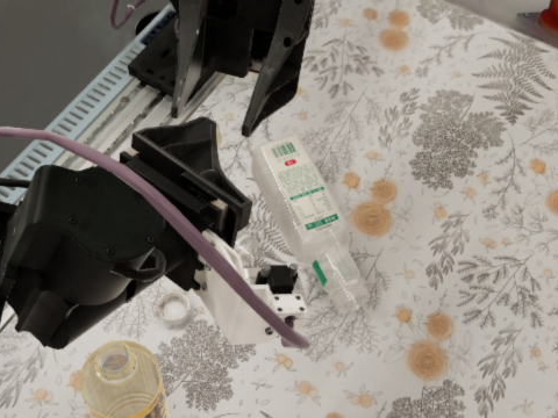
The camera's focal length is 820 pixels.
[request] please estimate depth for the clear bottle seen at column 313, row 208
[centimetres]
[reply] 86.3 cm
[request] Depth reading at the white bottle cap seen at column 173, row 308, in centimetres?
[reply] 85.0 cm
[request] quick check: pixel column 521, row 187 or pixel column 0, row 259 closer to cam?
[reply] pixel column 0, row 259
